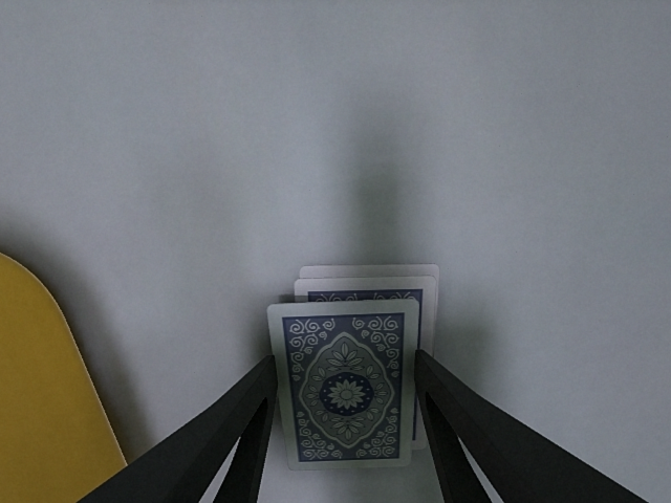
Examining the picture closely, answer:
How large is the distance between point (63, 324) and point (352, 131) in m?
0.137

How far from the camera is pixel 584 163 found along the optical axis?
0.305ft

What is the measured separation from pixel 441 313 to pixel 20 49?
180 millimetres

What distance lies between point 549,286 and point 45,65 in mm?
205

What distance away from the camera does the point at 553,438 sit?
121mm

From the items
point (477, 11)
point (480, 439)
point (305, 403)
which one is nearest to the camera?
point (480, 439)

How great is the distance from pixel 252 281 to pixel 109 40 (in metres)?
0.095

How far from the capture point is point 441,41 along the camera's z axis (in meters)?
0.086

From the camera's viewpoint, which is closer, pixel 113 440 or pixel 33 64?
pixel 33 64

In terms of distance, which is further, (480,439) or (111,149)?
(111,149)

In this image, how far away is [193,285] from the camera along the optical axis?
0.357ft

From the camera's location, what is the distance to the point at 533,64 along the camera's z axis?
0.283 feet

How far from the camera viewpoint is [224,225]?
0.337ft

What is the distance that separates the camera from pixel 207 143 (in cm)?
9.6

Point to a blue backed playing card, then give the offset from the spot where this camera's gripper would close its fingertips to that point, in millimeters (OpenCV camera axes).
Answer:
(339, 371), offset (-2, 3, 0)

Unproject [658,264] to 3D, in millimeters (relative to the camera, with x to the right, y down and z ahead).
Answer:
(133, 5, 100)

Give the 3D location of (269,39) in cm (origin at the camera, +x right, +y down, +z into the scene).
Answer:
(-2.2, -7.2, 8.8)

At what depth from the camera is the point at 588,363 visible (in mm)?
112
